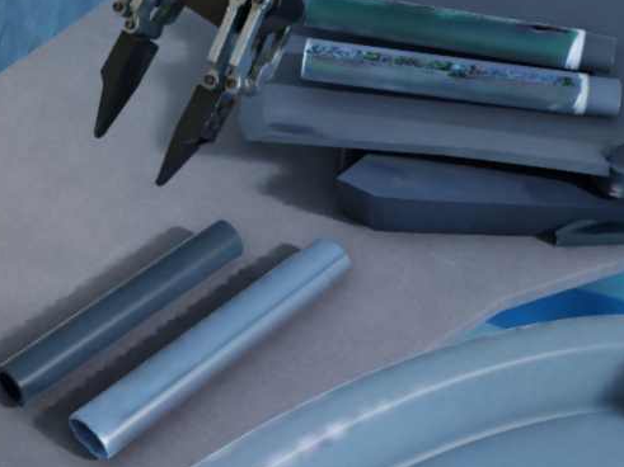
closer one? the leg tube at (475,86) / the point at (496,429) point at (496,429)
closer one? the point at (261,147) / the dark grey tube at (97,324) dark grey tube at (97,324)
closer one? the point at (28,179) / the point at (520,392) point at (520,392)
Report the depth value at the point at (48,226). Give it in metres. 0.90
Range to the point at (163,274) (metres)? 0.84
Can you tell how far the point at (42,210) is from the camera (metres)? 0.91
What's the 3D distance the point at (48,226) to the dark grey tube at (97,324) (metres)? 0.11
